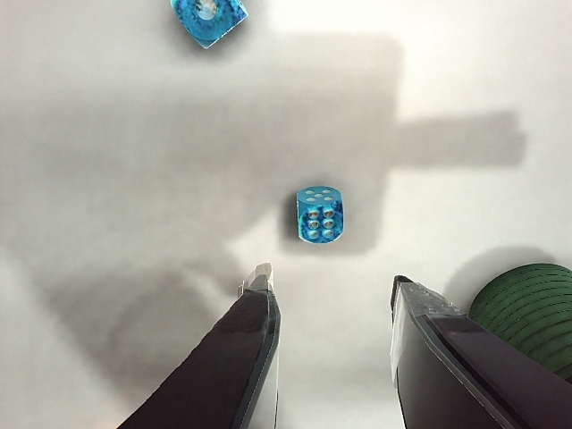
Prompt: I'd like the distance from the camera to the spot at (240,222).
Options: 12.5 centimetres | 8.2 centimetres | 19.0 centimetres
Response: 12.5 centimetres

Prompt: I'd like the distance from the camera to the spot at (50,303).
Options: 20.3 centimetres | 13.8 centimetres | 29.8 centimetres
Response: 13.8 centimetres

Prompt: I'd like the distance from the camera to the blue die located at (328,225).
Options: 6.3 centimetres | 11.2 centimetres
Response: 11.2 centimetres

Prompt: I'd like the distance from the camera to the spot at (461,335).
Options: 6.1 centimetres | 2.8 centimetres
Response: 6.1 centimetres

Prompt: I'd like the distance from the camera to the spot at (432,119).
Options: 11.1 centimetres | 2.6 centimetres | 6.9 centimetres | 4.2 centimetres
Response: 11.1 centimetres

